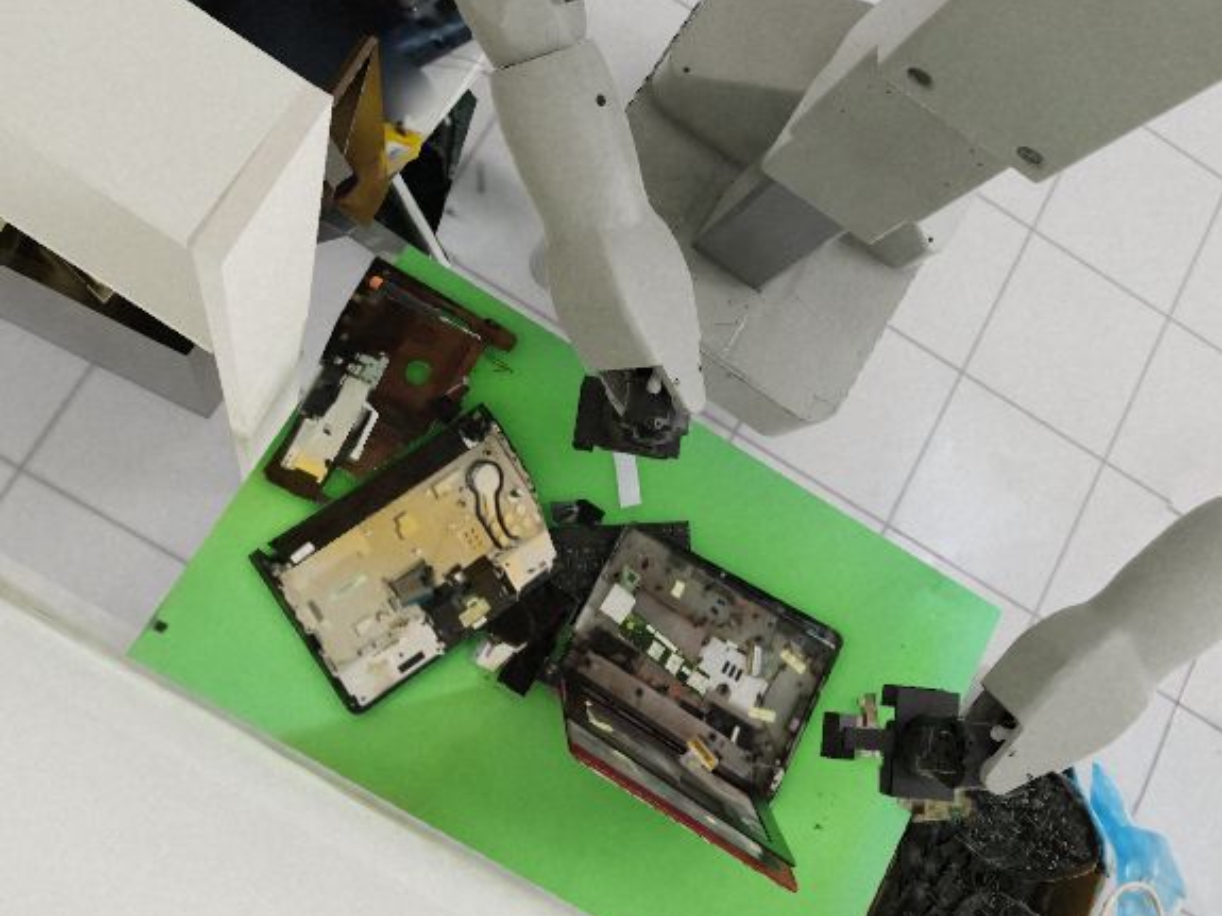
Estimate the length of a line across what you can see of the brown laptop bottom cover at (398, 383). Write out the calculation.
Real size ≈ 20.9 cm
Edges: (347, 476), (446, 297)
Size in the image = √((446 − 347)² + (476 − 297)²) = 205 px
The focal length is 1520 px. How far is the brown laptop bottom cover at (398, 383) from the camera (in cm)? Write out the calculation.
Distance from the camera = focal length × real size ÷ size in the image = 1520 × 20.9 ÷ 205 = 155.0 cm
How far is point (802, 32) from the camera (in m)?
2.104
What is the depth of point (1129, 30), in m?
1.108
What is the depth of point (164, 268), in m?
1.077
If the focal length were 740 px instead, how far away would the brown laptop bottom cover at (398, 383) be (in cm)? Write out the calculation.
Distance from the camera = focal length × real size ÷ size in the image = 740 × 20.9 ÷ 205 = 75.4 cm
